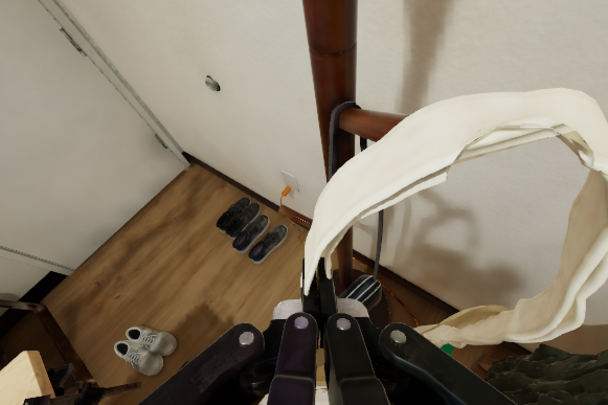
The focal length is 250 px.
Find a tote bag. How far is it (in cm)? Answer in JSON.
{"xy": [599, 237], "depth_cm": 5.8}
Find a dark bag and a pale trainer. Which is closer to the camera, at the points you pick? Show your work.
Dark bag: at (360, 290), depth ≈ 68.4 cm
Pale trainer: at (139, 359), depth ≈ 118.4 cm
Comparison: 68.4 < 118.4
Answer: dark bag
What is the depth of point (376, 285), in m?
0.681
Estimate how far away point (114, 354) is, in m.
1.280
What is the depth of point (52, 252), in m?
1.434
